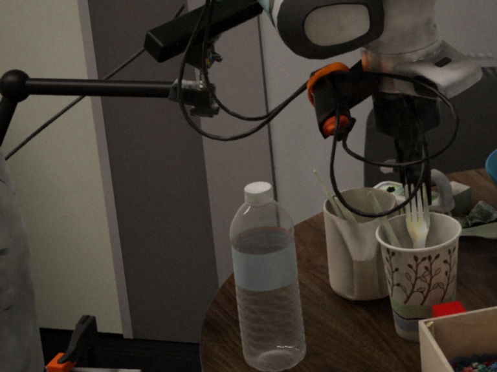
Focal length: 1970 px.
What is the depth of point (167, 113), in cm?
400.4
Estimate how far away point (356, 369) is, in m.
2.00
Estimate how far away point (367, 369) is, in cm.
199.5
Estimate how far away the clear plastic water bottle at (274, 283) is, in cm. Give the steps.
Real size ≈ 6.4 cm
Opposite edges: (235, 287), (298, 281)
Size in pixels = sqrt((298 - 235)^2 + (287 - 281)^2) = 63 px
Depth = focal length * real size / size in pixels = 1970 * 6.4 / 63 = 200.1 cm
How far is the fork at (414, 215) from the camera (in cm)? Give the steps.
Real size ≈ 2.5 cm
Opposite edges: (405, 216), (429, 215)
Size in pixels = sqrt((429 - 405)^2 + (216 - 215)^2) = 24 px
Depth = focal length * real size / size in pixels = 1970 * 2.5 / 24 = 205.2 cm
